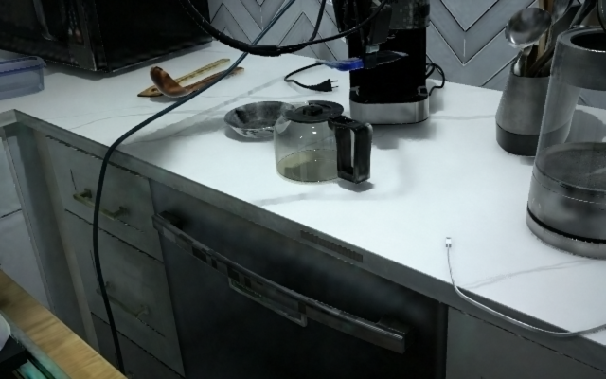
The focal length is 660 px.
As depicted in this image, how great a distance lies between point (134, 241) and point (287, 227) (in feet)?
1.648

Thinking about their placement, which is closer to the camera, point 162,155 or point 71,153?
point 162,155

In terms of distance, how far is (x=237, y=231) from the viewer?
102.5 cm

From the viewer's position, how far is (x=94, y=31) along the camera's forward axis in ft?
5.000

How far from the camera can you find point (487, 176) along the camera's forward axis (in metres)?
0.975

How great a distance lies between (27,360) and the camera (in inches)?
35.62

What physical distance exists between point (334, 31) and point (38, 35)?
2.459 ft

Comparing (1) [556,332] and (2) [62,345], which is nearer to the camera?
(1) [556,332]

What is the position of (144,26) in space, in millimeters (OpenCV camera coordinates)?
(-391, -403, 1626)

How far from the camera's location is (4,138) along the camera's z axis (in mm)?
1452

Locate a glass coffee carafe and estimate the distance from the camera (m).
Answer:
(315,149), 0.949 m

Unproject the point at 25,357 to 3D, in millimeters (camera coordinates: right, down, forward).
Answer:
(-378, 229, 897)

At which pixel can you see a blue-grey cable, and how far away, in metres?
(96, 239), 1.190 metres

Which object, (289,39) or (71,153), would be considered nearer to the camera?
(71,153)

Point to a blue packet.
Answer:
[355,62]

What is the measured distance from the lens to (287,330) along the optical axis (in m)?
1.030

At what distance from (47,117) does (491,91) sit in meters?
0.907

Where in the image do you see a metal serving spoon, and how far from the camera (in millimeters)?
[519,28], 904 millimeters

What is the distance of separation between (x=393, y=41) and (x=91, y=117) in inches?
24.54

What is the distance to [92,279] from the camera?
5.014ft

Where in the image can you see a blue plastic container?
(18,88)

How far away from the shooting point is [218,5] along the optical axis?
5.947ft
